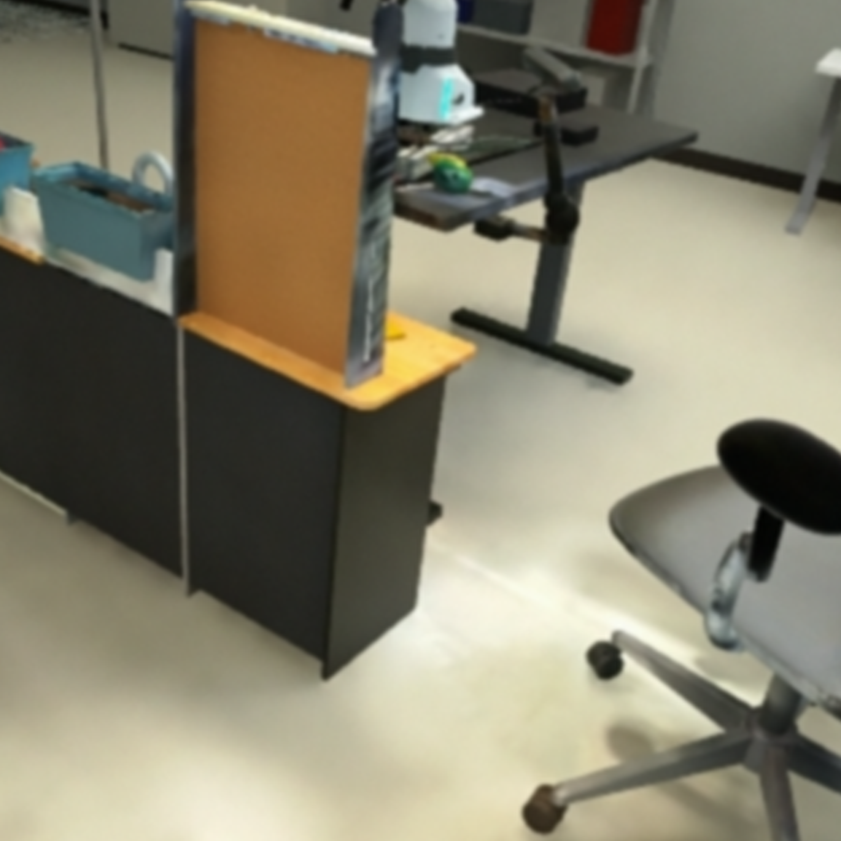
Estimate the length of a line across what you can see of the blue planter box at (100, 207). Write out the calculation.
Real span: about 14.3 cm
Edges: (83, 255), (113, 175)
Span in pixels = sqrt((113 - 83)^2 + (255 - 175)^2) = 85 px
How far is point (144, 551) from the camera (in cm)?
191.3
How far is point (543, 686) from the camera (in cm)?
182.5
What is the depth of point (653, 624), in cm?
202.4
